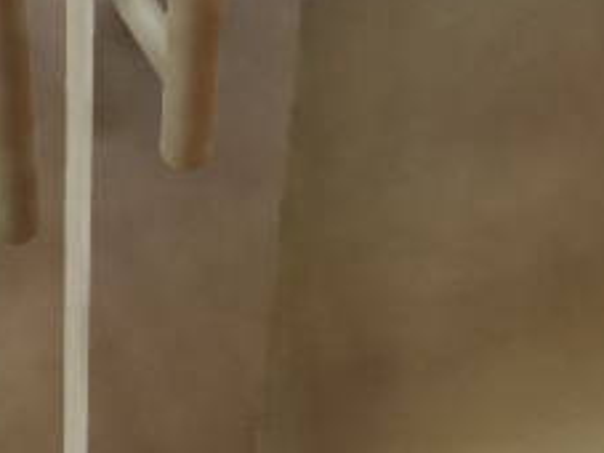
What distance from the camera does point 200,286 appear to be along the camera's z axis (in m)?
0.901

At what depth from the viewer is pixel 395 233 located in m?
0.952

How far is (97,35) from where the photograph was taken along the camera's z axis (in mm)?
779

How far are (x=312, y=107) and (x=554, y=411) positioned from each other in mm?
269

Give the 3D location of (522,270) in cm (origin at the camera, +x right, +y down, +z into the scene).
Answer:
(6.7, 1.3, 101.4)

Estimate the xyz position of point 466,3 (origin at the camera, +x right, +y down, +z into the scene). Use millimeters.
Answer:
(43, -57, 870)

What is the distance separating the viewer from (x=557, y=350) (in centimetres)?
107.4

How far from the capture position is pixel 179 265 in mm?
886

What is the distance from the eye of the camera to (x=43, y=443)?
92.8 cm

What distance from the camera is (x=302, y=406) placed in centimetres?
101.2

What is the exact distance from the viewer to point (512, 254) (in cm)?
100.1

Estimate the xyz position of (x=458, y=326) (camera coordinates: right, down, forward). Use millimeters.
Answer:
(48, 30, 1023)

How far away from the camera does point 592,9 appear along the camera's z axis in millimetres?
906
